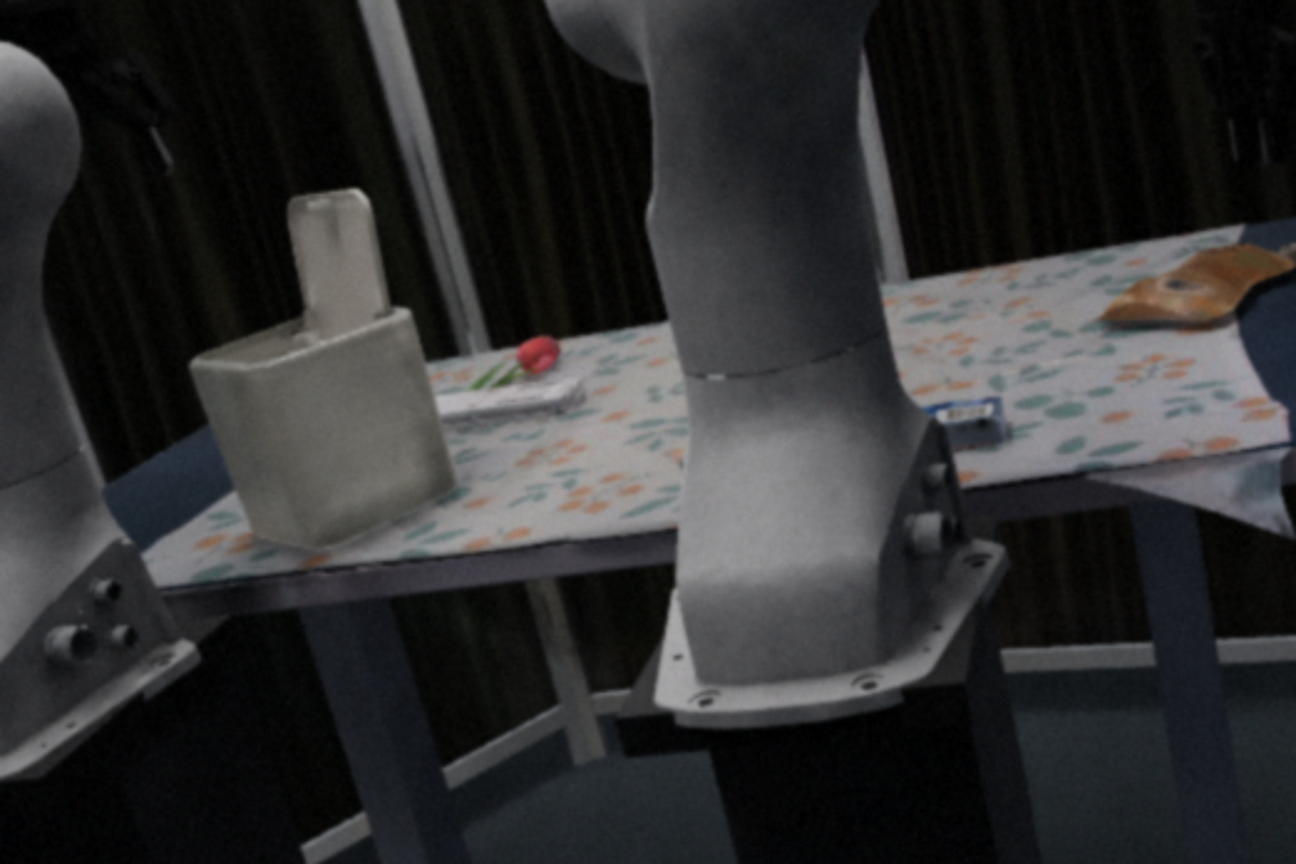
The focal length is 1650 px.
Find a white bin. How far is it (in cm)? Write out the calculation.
Position in the image: (336, 425)
Endpoints: (206, 412), (417, 334)
Size in the image = √((417 − 206)² + (412 − 334)²) = 225 px
Actual size ≈ 17.0 cm
Depth = focal length × actual size ÷ size in the image = 1650 × 17.0 ÷ 225 = 124.7 cm
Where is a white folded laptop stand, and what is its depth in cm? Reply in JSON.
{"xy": [554, 393], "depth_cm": 145.1}
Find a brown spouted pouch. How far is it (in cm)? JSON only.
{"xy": [1195, 294], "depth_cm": 126.0}
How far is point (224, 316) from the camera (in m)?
2.015
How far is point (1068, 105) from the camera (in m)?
1.938
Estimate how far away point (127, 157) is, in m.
1.925
